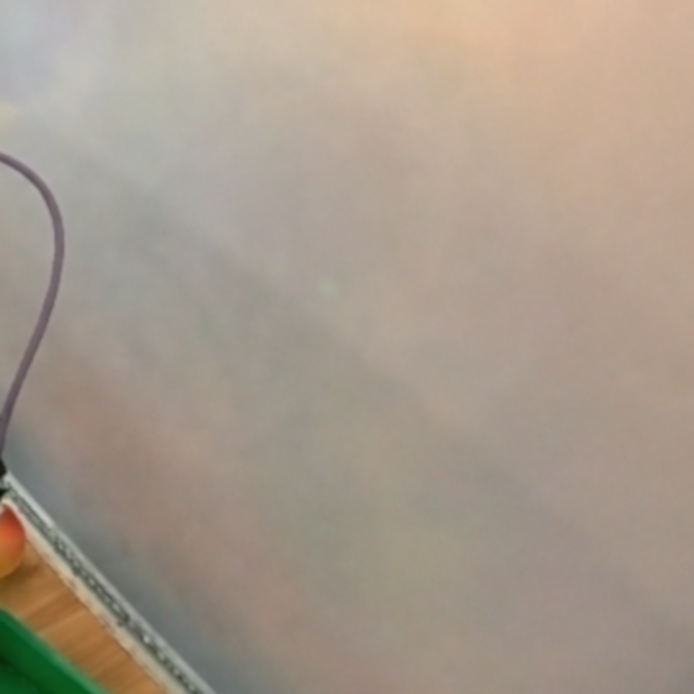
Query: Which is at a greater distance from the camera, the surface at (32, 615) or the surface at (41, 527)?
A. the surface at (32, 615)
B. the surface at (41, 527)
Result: B
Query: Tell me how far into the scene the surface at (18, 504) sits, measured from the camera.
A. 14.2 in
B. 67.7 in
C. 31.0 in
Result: C
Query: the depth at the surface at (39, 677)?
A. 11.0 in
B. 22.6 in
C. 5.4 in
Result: B
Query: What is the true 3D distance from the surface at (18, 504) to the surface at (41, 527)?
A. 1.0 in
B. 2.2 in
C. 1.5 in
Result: C
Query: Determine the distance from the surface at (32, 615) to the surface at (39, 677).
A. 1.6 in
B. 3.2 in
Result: B
